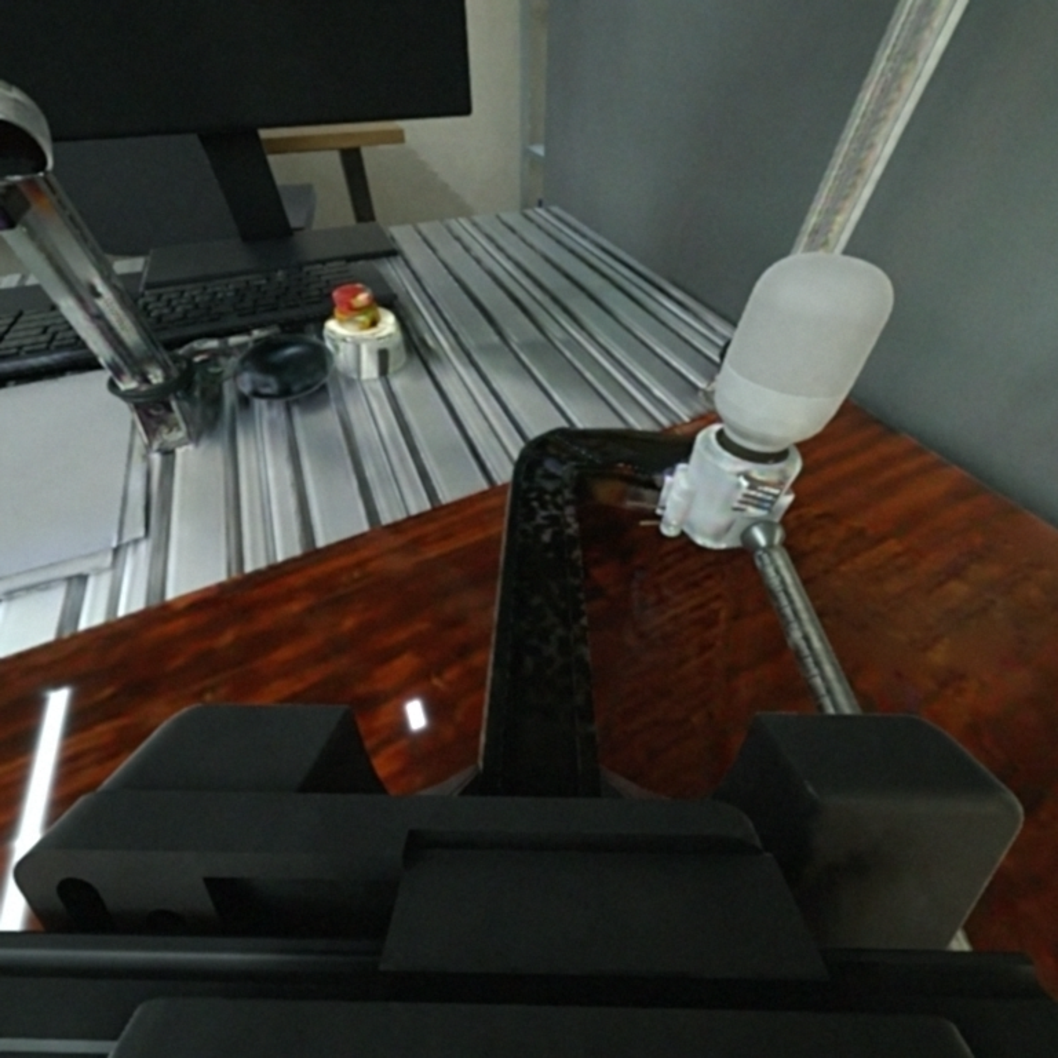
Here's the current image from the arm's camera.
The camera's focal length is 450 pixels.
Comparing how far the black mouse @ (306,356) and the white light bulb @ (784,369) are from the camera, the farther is the black mouse.
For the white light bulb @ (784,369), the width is 0.047 m.
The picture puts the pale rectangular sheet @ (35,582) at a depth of 0.247 m.
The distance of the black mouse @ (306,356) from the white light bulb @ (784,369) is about 0.322 m.
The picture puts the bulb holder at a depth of 0.208 m.
